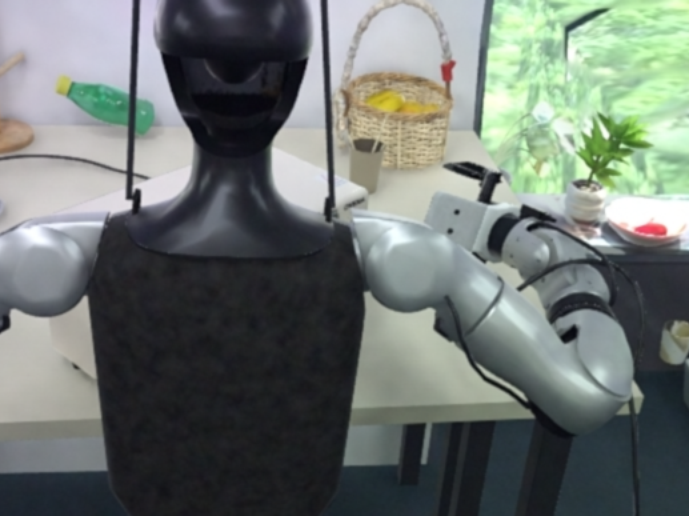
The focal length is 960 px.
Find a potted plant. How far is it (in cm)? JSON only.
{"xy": [588, 191], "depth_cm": 228.7}
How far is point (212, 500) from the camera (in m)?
0.775
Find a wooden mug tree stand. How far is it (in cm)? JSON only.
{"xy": [12, 132], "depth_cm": 153.0}
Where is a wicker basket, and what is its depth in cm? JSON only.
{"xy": [403, 143], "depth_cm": 147.7}
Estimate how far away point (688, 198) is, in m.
2.500
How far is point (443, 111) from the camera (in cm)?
146.8
